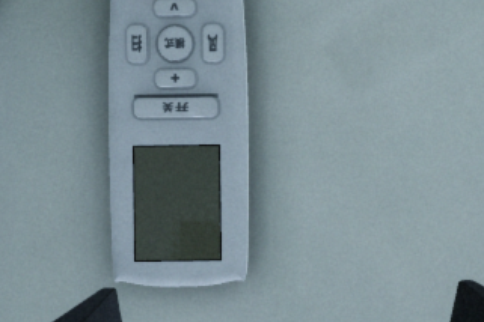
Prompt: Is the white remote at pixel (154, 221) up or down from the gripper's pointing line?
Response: down

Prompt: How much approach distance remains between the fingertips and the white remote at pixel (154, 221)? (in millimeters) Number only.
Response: 58

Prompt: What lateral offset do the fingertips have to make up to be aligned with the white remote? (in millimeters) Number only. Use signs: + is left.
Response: 43

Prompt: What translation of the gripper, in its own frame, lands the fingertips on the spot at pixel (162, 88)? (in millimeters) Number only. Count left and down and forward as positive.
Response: (41, -27, 79)

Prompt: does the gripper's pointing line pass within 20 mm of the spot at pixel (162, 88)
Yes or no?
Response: no

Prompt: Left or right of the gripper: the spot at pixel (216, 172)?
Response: left

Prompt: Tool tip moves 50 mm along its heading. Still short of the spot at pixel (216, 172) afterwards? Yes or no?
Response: yes

